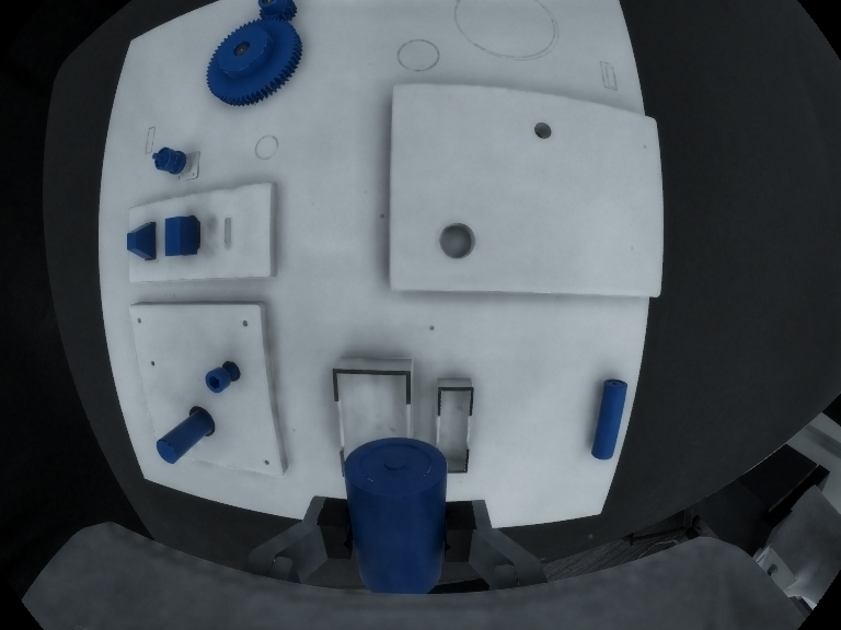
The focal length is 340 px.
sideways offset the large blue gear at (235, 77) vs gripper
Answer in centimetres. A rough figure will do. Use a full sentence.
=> The side-to-side move that centers the gripper on the large blue gear at (235, 77) is 10 cm to the left.
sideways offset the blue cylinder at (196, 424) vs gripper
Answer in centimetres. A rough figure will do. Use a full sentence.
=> The side-to-side move that centers the gripper on the blue cylinder at (196, 424) is 13 cm to the left.
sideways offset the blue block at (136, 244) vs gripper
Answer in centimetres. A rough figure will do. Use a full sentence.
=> The side-to-side move that centers the gripper on the blue block at (136, 244) is 16 cm to the left.
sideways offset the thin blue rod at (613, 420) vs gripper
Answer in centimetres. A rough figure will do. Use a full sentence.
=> The side-to-side move that centers the gripper on the thin blue rod at (613, 420) is 12 cm to the right.
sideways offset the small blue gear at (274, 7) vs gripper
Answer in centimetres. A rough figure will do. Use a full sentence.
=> The side-to-side move that centers the gripper on the small blue gear at (274, 7) is 8 cm to the left.
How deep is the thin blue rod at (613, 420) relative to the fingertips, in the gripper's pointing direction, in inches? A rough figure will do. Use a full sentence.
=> The axial distance from the jaws to the thin blue rod at (613, 420) is 2 in.
